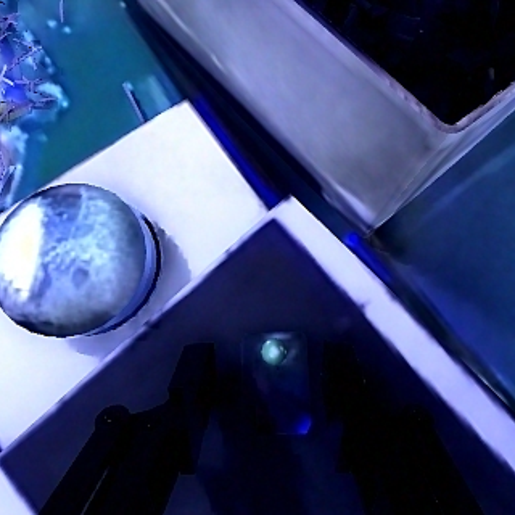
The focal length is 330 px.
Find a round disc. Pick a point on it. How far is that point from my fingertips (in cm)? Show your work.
Where the fingertips would meet: at (268, 358), depth ≈ 10.8 cm
Round disc: at (100, 245), depth ≈ 11.0 cm
Ahead = object depth − fingertip depth = 11.0 − 10.8 = 0.2 cm
Right of the fingertips ≈ -5.5 cm
Down from the fingertips ≈ -3.7 cm
Distance = √(ahead² + right² + down²) = √(0.2² + (-5.5)² + (-3.7)²) = 6.6 cm
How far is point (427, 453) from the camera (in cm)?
7.2
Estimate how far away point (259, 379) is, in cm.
11.3
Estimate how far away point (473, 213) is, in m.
0.137
